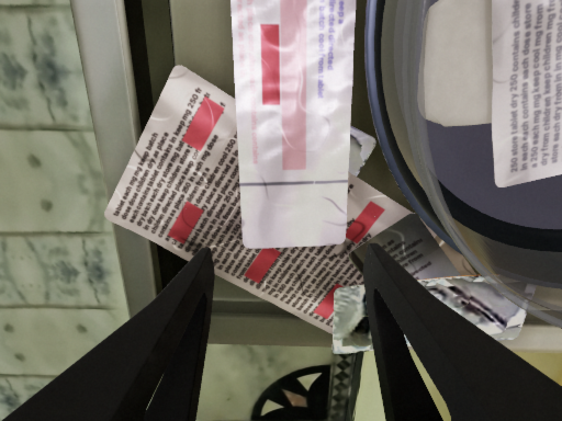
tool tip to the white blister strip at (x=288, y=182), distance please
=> 0.030 m
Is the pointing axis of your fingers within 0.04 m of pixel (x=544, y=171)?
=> no
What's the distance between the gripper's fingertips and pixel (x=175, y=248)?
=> 0.060 m
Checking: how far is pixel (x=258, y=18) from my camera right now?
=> 0.119 m
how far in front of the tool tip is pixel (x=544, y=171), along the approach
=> 0.020 m
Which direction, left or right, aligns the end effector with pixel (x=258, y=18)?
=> left
